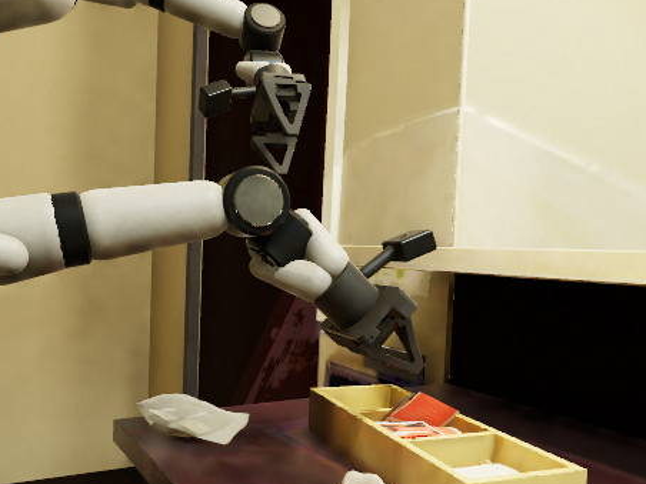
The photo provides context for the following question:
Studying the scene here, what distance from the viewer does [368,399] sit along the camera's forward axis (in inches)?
31.04

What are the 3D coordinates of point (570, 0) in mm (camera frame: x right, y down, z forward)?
(496, -480, 1274)

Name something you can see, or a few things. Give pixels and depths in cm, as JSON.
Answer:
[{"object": "red creamer packet", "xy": [438, 414], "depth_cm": 65.5}]

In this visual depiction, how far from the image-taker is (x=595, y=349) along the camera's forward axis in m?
0.861

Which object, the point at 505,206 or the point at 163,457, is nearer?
the point at 163,457

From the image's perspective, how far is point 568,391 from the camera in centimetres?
89.1

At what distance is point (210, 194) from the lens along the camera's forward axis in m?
0.542

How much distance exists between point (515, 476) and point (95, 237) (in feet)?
1.294

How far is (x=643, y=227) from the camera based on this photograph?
1.444 meters

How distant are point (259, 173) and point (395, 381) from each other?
0.685m

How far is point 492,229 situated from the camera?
3.795 feet

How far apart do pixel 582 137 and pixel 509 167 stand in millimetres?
237

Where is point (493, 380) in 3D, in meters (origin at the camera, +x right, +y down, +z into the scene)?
(0.285, 0.233, 1.008)

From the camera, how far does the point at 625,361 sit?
82.3cm

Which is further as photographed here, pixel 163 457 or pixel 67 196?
pixel 163 457

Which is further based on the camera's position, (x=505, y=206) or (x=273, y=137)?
(x=505, y=206)

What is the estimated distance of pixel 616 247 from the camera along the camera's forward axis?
4.543 feet

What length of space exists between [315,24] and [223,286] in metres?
0.874
